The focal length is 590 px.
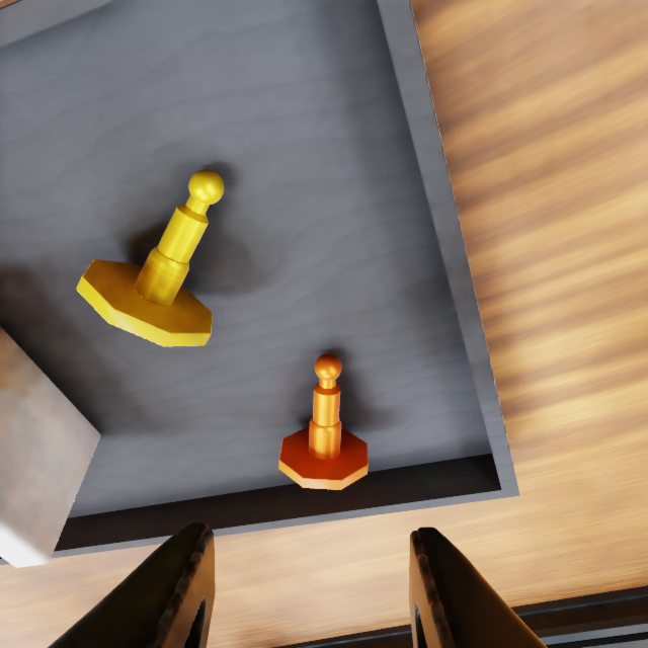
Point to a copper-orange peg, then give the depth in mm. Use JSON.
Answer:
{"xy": [318, 466], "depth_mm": 135}

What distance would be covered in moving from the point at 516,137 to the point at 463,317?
0.032 meters

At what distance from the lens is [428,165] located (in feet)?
0.293

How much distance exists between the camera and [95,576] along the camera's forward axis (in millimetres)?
223

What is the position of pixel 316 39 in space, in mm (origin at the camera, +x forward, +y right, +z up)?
(89, -1, 42)

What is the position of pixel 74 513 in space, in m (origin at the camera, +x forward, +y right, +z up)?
(0.184, -0.077, -0.059)

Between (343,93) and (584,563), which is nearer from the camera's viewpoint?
(343,93)

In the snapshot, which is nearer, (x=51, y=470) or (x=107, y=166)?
(x=107, y=166)

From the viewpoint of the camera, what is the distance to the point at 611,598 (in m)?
0.207

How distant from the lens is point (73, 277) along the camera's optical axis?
0.398 ft

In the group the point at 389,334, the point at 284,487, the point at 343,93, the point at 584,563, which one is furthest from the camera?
the point at 584,563

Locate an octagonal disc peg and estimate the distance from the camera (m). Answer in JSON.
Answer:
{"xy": [156, 319], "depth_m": 0.101}

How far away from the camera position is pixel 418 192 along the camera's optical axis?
105 mm

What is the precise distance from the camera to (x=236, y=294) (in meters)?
0.122

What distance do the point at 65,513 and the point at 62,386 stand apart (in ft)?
0.098

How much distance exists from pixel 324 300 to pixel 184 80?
0.049 m

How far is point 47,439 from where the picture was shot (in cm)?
13.6

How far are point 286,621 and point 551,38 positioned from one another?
0.229 meters

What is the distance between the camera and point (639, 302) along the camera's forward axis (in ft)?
0.406
